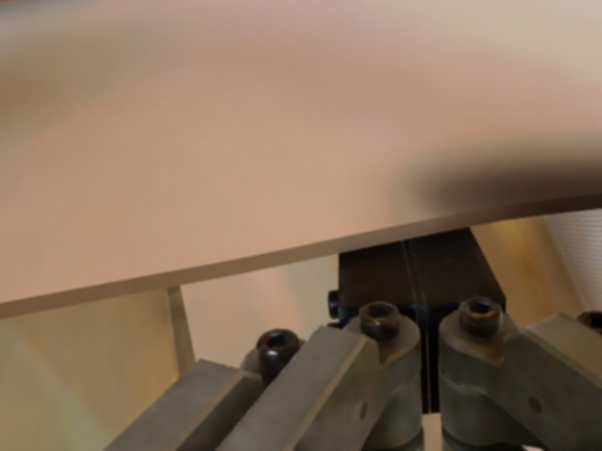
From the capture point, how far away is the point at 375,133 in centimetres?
11.2

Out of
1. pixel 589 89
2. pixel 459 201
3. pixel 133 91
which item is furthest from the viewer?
pixel 133 91

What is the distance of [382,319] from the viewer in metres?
0.07

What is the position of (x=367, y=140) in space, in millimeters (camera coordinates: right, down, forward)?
(14, -18, 110)

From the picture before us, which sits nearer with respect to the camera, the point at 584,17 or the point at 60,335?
the point at 584,17

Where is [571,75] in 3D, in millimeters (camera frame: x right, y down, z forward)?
(60, -33, 114)

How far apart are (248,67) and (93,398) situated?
5.75 inches

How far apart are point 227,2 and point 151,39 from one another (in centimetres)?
2.5

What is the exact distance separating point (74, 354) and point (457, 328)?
0.18m

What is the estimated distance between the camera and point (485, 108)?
0.368ft

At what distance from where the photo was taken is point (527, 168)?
93 millimetres

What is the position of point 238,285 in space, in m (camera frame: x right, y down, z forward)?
(-0.036, 0.035, 0.308)

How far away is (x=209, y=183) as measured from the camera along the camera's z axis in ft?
0.36

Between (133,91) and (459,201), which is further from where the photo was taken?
(133,91)

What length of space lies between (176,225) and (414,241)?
4.4cm

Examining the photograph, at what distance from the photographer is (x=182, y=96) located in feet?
0.44

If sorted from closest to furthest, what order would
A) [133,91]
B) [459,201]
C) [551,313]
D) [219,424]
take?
[219,424] → [459,201] → [133,91] → [551,313]

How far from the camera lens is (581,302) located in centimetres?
30.5

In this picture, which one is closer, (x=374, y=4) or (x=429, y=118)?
(x=429, y=118)

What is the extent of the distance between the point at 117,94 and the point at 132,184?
0.04 metres

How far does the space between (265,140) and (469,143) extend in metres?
0.04

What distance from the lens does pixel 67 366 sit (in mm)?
198

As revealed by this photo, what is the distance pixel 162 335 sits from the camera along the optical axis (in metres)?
0.31
